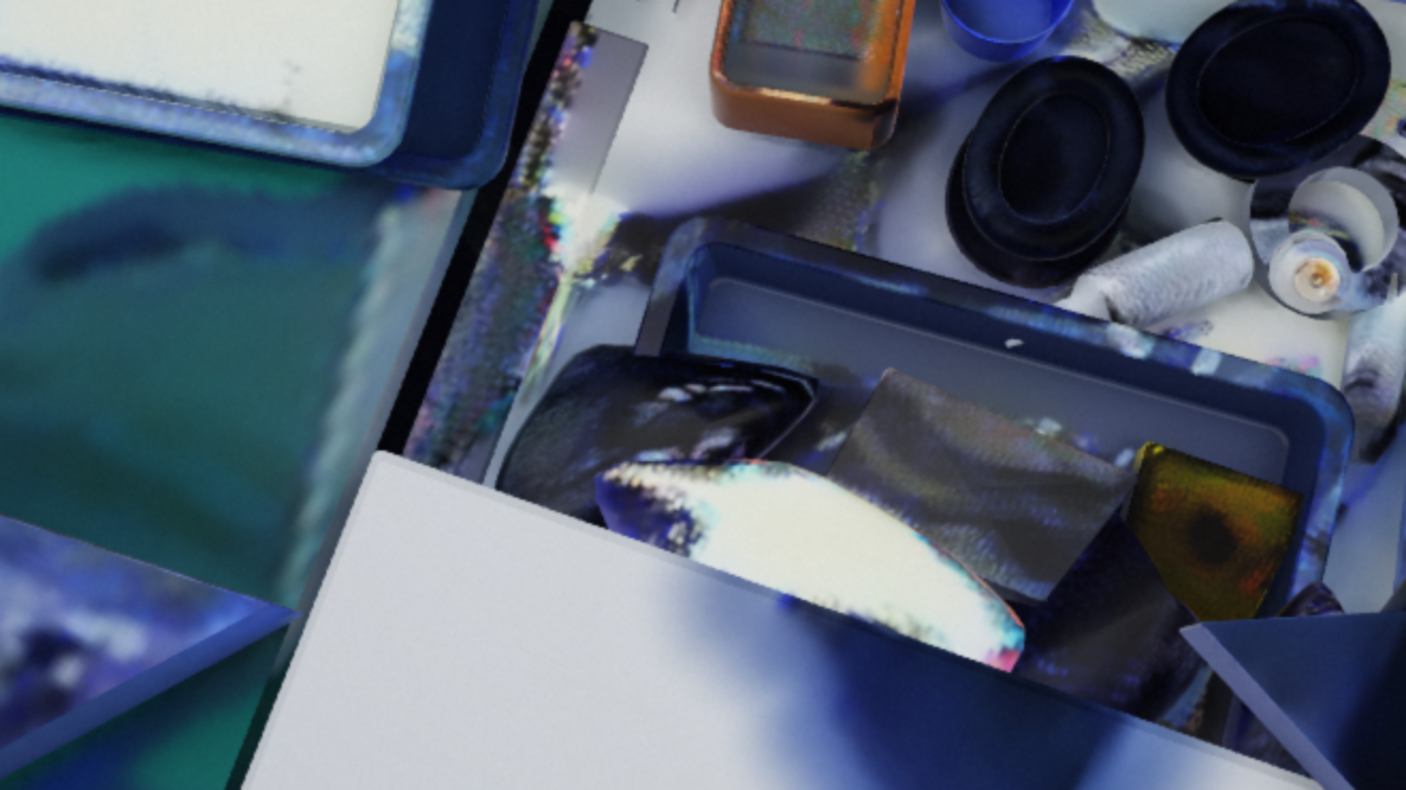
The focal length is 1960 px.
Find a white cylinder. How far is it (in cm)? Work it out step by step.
Position in the image: (1183, 278)
Opposite edges: (1139, 247), (1169, 319)
Span in pixels = √((1169 - 1139)² + (319 - 247)²) = 78 px
Real span ≈ 3.6 cm
Distance = focal length × real span / span in pixels = 1960 × 3.6 / 78 = 90.5 cm
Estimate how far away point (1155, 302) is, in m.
0.899
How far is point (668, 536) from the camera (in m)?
0.805
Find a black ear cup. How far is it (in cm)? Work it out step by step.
Position in the image: (1033, 178)
Opposite edges: (1007, 251), (1100, 64)
Span in pixels = √((1100 - 1007)² + (251 - 64)²) = 209 px
Real span ≈ 9.9 cm
Distance = focal length × real span / span in pixels = 1960 × 9.9 / 209 = 92.8 cm
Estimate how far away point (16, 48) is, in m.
0.914
